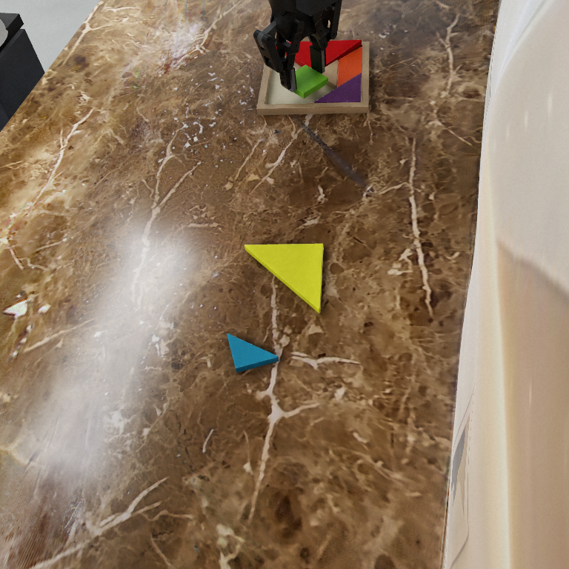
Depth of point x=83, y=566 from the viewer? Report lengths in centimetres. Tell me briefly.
Depth: 56.1 cm.
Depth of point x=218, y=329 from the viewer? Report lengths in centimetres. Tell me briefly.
Depth: 69.8 cm.
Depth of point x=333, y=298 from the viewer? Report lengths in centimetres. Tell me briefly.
Depth: 70.7 cm.
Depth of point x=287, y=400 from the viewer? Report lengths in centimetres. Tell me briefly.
Depth: 63.8 cm.
